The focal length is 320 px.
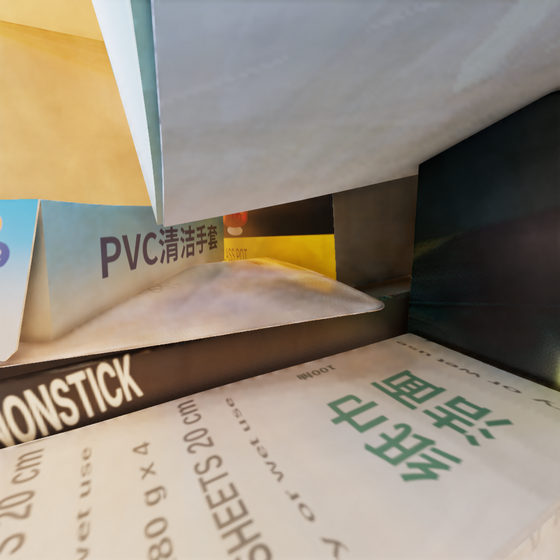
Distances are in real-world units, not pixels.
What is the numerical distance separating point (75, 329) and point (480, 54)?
0.178 m

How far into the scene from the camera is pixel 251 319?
14.9cm

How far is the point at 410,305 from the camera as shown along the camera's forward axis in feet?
0.727

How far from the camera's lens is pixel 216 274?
22.9cm

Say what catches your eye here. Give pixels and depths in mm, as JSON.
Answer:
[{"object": "flat beige packet", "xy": [211, 301], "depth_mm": 167}]

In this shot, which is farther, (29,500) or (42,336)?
(42,336)

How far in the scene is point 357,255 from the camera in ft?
0.785

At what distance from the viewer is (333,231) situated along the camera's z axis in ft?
0.746

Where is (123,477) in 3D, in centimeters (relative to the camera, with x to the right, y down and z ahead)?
(-5.4, 6.8, 10.9)

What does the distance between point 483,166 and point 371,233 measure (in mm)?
87

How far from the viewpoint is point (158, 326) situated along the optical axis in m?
0.143

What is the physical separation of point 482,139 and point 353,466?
17.3 centimetres

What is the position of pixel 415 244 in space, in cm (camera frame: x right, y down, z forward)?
(9.1, -2.4, 21.3)

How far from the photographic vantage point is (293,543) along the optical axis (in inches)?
3.29

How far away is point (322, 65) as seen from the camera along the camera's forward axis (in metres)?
0.073

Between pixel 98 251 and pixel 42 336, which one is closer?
pixel 42 336

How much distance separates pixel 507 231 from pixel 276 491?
16.3cm

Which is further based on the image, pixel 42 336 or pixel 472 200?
pixel 472 200
